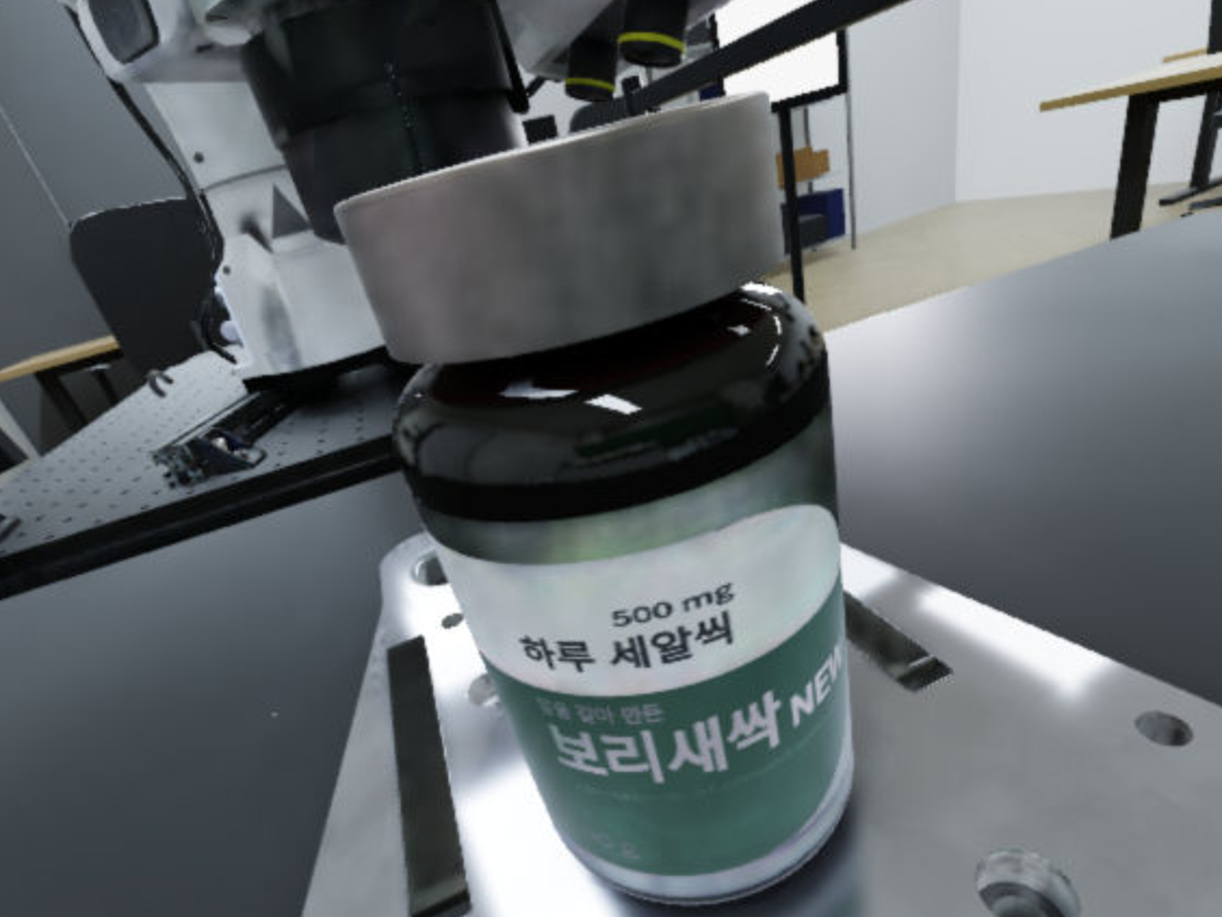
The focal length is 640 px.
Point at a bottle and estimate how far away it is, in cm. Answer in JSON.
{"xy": [713, 629], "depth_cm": 8.1}
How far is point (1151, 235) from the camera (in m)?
0.49
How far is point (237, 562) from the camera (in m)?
0.34
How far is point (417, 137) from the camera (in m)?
0.17
